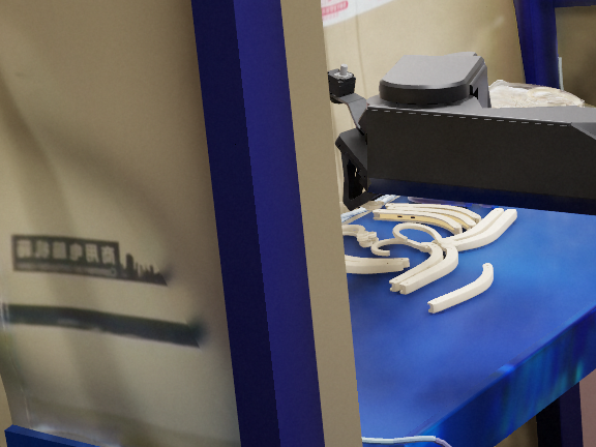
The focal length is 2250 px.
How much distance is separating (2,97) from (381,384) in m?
0.438

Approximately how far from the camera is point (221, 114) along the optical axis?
1665 millimetres

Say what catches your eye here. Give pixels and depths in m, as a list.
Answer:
- assembled hanger (431, 272): 2.310 m

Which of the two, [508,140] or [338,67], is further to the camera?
[338,67]

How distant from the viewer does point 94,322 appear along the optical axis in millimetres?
1939

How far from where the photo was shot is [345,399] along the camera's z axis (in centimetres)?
177.5

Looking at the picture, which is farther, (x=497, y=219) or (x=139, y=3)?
(x=497, y=219)

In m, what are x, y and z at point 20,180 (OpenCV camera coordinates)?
(-0.242, -0.037, 1.952)

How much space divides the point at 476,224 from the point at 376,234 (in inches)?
4.69

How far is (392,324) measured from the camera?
220.6 centimetres

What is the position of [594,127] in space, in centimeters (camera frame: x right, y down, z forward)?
(25.2, -8.1, 191.0)

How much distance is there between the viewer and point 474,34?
9.108 feet

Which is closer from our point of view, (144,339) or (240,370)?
(240,370)

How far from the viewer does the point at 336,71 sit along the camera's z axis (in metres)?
2.412

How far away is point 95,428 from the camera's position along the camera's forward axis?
6.495ft

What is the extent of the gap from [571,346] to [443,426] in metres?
0.240

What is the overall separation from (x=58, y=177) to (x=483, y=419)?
0.444 meters

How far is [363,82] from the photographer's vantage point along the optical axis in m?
2.562
